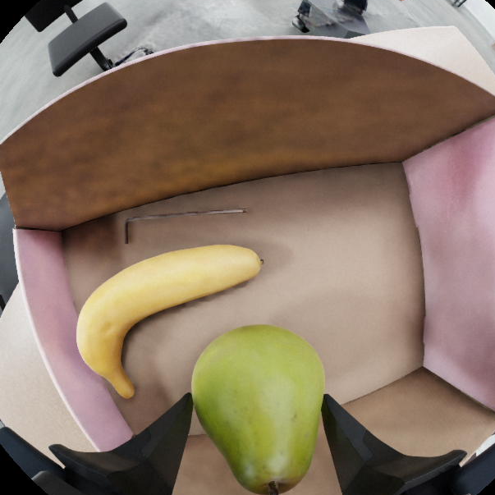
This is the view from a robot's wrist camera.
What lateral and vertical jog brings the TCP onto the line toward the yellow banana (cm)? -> 4.5 left, then 5.8 up
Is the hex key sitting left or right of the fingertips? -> left
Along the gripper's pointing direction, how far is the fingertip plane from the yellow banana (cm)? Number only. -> 2.1
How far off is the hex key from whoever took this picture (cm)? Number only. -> 14.7
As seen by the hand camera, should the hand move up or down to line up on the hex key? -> up
